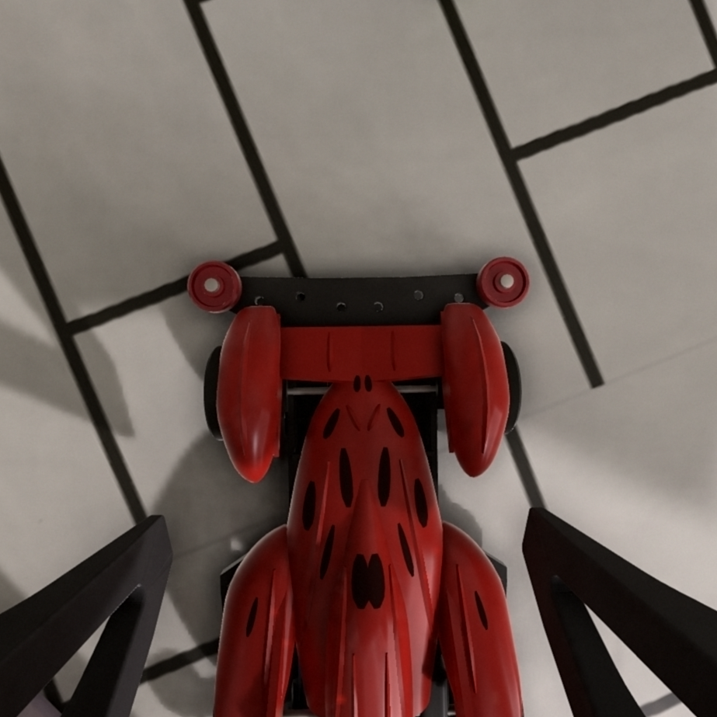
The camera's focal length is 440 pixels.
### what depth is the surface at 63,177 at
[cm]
Looks like 12.4 centimetres.

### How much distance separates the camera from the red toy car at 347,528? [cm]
Its depth is about 10.1 centimetres.

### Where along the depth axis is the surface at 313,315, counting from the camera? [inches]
Estimated at 4.7 inches.

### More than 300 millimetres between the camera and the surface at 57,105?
No

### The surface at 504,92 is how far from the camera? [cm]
I'd estimate 12.8 centimetres.

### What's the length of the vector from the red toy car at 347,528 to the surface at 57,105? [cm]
About 13.9 centimetres.

